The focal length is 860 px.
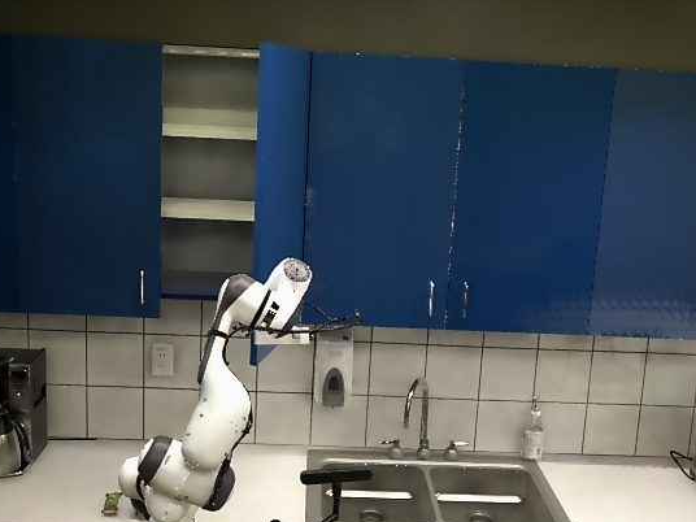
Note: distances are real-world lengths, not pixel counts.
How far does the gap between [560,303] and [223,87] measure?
51.52 inches

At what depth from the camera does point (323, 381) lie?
9.905ft

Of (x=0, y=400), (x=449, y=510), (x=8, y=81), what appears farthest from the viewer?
(x=449, y=510)

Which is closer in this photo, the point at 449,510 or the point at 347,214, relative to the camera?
the point at 347,214

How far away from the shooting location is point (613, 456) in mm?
3215

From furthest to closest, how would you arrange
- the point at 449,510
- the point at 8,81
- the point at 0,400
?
the point at 449,510
the point at 0,400
the point at 8,81

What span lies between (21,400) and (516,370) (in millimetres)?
1709

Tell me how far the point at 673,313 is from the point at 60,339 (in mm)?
2077

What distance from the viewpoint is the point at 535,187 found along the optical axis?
8.612 feet

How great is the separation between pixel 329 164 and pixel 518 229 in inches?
24.33

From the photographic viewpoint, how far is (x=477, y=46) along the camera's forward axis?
2553 mm

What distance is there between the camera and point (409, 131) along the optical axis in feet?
8.451

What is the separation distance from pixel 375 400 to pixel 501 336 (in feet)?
1.680

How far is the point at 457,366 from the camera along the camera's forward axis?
10.255 ft

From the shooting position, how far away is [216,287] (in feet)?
9.130

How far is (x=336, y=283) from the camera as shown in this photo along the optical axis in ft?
8.747

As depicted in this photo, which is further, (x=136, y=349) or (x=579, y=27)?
(x=136, y=349)

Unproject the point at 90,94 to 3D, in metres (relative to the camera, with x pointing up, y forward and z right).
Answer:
(0.490, 2.524, -0.756)

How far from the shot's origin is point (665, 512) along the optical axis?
2804 millimetres

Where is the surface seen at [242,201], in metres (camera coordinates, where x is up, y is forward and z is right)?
(0.202, 2.935, -0.361)

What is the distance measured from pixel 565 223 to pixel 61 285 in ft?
5.115

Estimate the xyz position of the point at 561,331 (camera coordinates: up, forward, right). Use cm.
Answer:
(-22.4, 272.3, 67.6)
